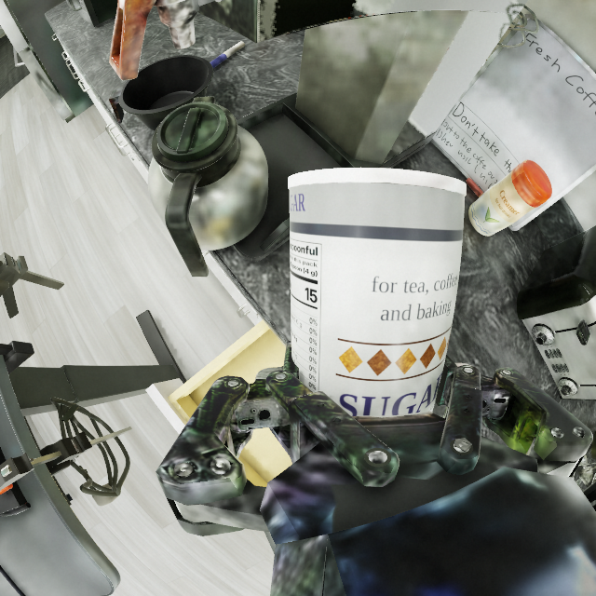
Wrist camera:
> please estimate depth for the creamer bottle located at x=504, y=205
394 millimetres
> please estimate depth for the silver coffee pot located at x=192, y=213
321 millimetres
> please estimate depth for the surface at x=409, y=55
232 millimetres
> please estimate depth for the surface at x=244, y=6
91 millimetres
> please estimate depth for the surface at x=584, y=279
307 millimetres
